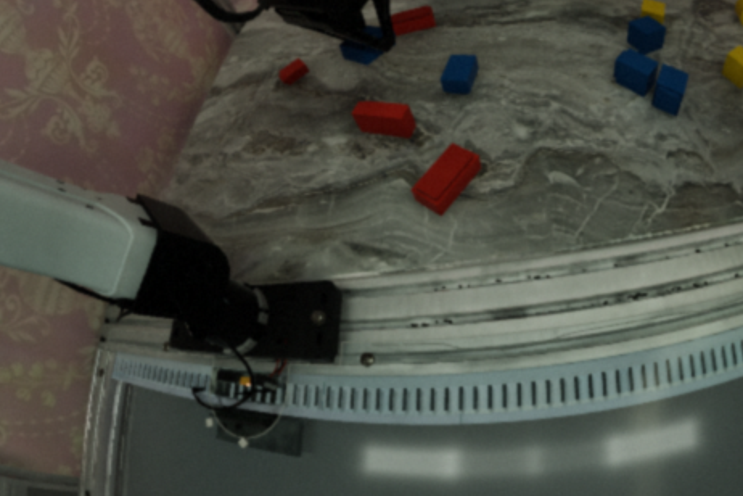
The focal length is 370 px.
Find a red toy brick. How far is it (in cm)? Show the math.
Pixel: (365, 118)
Endpoints: (350, 113), (414, 122)
Apparent size = √((414 - 350)² + (122 - 113)²) = 65 px
True size ≈ 7.1 cm
Distance = focal length × true size / apparent size = 370 × 7.1 / 65 = 40.4 cm
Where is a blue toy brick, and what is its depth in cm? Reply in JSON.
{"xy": [455, 73], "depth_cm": 38.9}
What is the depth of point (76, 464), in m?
0.341
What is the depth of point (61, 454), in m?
0.326
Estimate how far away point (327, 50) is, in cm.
55.8
